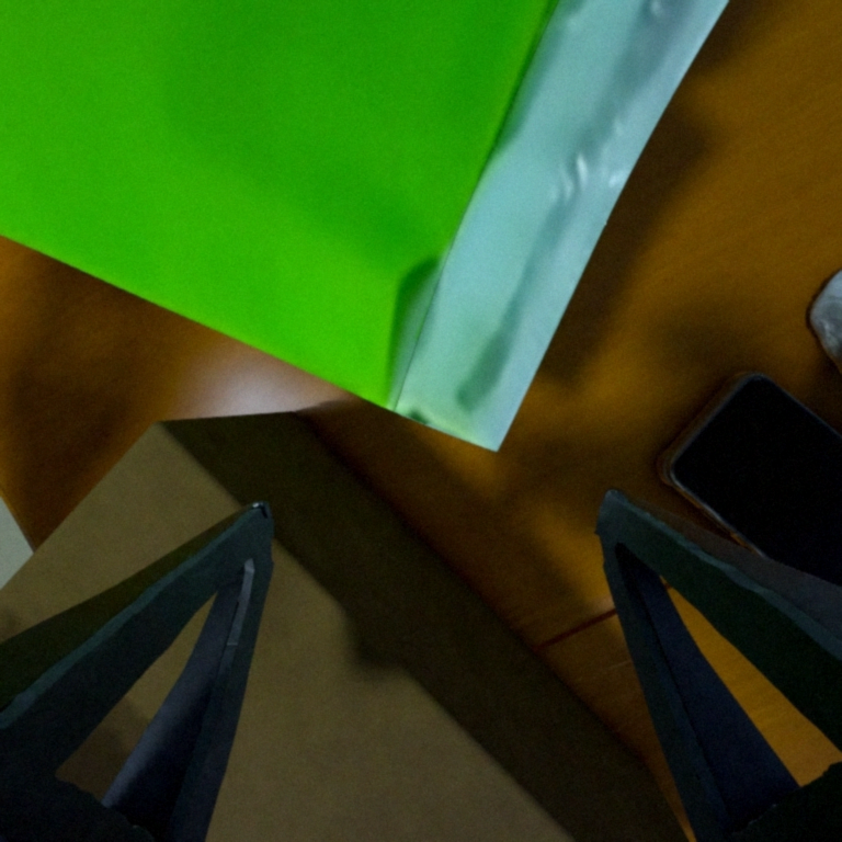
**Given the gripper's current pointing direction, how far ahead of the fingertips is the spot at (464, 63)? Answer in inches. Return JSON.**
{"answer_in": 2.9}

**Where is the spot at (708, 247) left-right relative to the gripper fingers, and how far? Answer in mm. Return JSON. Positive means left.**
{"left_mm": -163}

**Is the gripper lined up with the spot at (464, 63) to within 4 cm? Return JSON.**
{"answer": false}

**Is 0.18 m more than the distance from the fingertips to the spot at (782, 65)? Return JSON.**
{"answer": false}

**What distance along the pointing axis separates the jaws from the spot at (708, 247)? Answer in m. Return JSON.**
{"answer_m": 0.165}

